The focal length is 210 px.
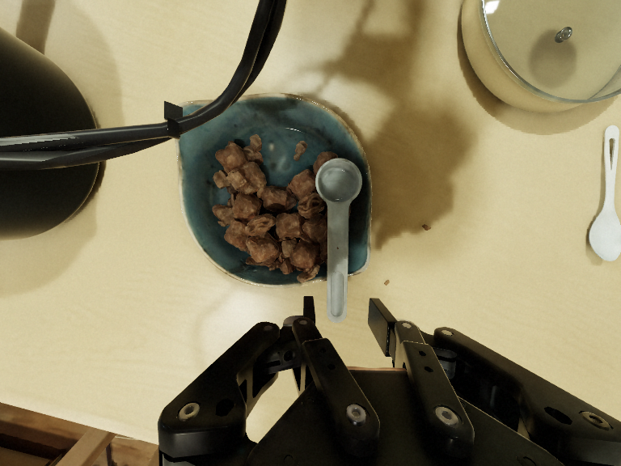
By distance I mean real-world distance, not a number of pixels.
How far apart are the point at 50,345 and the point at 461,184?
1.642 feet

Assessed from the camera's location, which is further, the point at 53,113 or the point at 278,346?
the point at 53,113

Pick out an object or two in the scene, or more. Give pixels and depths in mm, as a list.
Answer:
- white plastic spoon [607,241]: 242 mm
- grey measuring spoon [335,188]: 203 mm

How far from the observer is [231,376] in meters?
0.073

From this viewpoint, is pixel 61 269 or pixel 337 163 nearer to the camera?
pixel 337 163

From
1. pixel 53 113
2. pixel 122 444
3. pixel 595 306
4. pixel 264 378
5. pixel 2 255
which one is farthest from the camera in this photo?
pixel 122 444

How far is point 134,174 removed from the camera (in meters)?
0.225

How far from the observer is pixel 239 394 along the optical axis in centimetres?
6.6

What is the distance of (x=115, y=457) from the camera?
1060 millimetres

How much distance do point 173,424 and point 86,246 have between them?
274mm

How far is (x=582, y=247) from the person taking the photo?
0.246 metres

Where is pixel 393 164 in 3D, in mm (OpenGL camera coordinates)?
(93, 77, -233)

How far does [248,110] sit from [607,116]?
1.309 feet

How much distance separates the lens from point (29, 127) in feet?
0.525

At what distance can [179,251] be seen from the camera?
9.14 inches

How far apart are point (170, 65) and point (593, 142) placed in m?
0.478

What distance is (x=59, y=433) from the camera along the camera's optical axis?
1042 millimetres

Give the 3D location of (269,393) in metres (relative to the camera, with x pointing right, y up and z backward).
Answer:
(-0.049, -0.191, -0.247)
